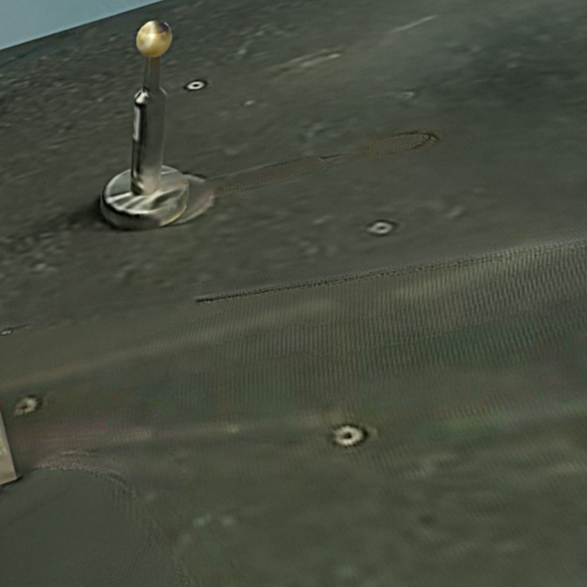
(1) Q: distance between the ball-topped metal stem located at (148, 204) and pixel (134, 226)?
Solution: My estimate is 0.021 m.
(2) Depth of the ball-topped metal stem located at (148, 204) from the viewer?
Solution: The camera is 0.745 m from the ball-topped metal stem located at (148, 204).
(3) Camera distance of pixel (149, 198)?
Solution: 0.750 m, roughly.
